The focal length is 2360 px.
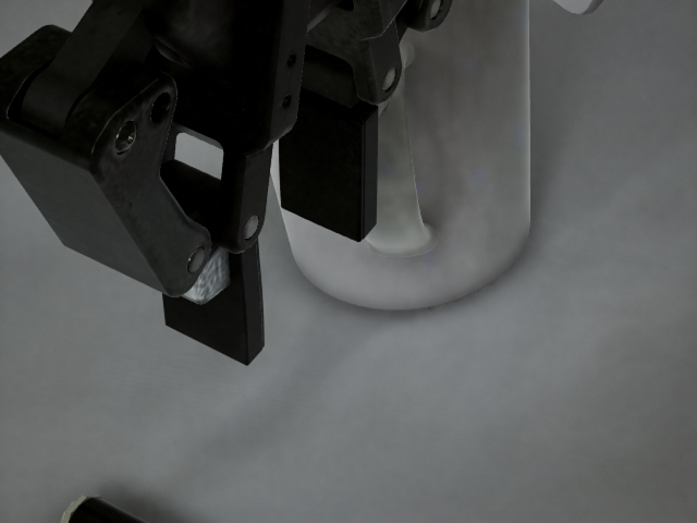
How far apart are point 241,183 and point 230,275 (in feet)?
0.102

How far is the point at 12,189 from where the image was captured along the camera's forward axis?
721 millimetres

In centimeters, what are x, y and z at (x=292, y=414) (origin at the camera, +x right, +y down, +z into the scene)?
(-1.5, 4.1, 63.5)

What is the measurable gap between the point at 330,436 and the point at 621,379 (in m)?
0.079

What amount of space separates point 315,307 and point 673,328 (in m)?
0.101

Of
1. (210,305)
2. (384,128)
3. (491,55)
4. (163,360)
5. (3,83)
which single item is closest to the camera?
(3,83)

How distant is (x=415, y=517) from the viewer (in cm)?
60.3

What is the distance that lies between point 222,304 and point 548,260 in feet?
0.676

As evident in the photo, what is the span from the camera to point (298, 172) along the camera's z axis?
1.670 ft

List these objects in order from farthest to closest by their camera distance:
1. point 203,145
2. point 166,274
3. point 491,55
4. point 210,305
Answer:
point 203,145 → point 491,55 → point 210,305 → point 166,274

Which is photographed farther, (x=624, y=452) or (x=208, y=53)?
(x=624, y=452)

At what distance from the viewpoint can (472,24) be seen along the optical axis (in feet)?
1.955

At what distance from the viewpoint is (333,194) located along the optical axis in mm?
507

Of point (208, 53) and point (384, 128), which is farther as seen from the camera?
point (384, 128)

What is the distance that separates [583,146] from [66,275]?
0.516ft

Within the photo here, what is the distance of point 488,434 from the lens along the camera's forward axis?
0.621 meters

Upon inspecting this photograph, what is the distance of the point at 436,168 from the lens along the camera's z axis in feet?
2.042

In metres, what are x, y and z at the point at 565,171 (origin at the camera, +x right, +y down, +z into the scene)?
(0.064, -0.026, 0.696)

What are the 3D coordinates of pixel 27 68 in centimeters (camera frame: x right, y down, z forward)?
(-5.5, -3.3, 40.2)

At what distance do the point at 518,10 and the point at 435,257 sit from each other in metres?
0.075

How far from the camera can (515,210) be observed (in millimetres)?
656

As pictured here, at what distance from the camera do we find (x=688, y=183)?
685 millimetres

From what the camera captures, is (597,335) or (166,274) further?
(597,335)
